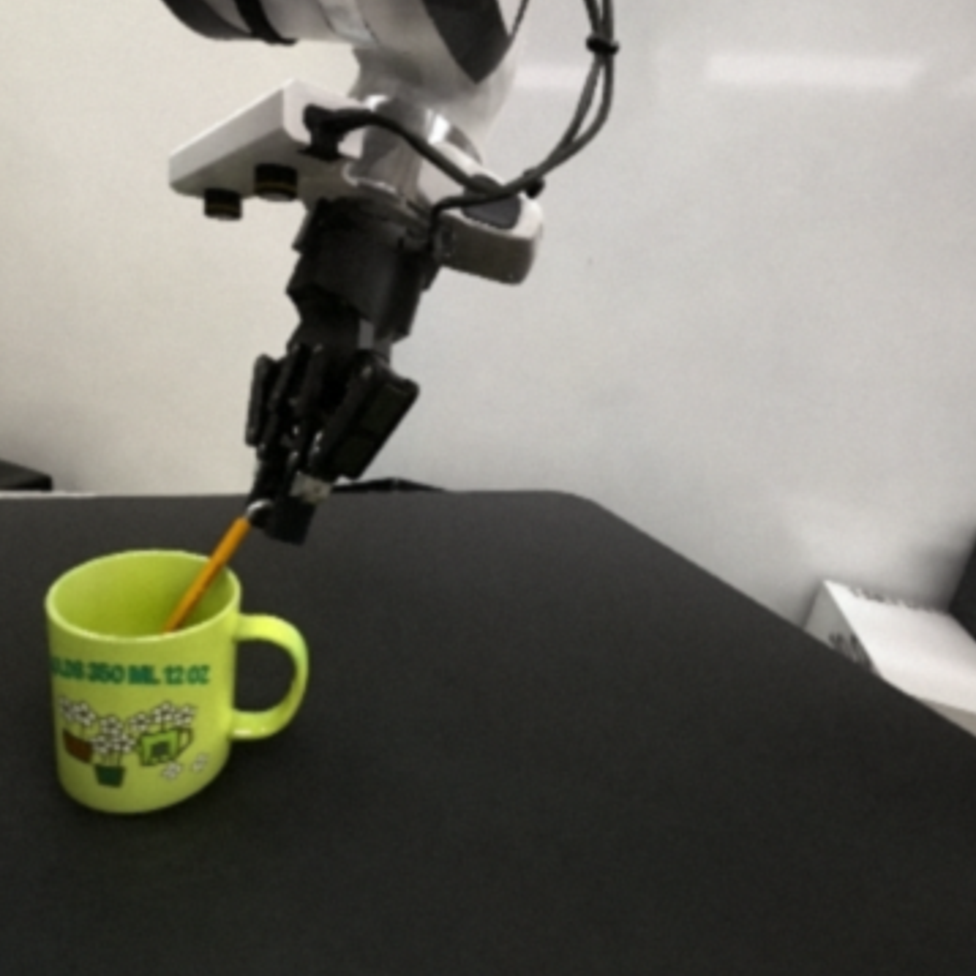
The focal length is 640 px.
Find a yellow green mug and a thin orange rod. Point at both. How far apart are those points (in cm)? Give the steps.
Yellow green mug: pixel (175, 726), depth: about 29.3 cm
Thin orange rod: pixel (246, 519), depth: about 33.8 cm
Offset in the image plane: about 9.3 cm
Depth offset = 33.8 - 29.3 = 4.5 cm
Total distance = sqrt(offset in the image plane^2 + depth offset^2) = sqrt(9.3^2 + 4.5^2) = 10.3 cm
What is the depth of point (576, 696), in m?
0.431
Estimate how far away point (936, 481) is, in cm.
91.8
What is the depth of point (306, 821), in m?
0.310
